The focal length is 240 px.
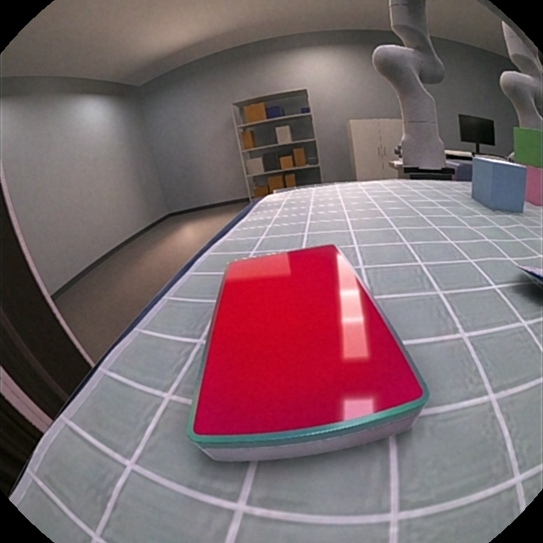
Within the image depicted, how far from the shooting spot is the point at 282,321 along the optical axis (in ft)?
0.33

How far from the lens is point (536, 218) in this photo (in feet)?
0.62

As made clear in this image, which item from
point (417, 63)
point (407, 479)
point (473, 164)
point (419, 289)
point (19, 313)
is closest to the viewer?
point (407, 479)

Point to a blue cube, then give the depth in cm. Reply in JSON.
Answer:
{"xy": [495, 177], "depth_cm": 21.0}

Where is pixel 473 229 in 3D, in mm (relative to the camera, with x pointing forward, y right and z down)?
(194, 220, -46)

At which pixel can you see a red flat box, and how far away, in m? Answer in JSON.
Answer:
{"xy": [277, 344], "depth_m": 0.089}

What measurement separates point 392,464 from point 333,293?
3.11 inches

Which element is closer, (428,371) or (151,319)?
(428,371)

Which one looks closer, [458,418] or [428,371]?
[458,418]

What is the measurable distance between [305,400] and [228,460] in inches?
1.45

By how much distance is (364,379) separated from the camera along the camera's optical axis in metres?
0.07

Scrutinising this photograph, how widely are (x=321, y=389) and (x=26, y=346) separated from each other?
0.65m

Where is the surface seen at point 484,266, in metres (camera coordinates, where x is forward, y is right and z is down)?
(0.134, 0.165, -0.004)

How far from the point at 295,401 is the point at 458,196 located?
43.2 centimetres

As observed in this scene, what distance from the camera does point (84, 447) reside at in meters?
0.06

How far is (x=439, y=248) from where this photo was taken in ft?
0.57

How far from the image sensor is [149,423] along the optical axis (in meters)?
0.08

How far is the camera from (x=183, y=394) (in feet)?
0.32

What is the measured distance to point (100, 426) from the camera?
76 millimetres
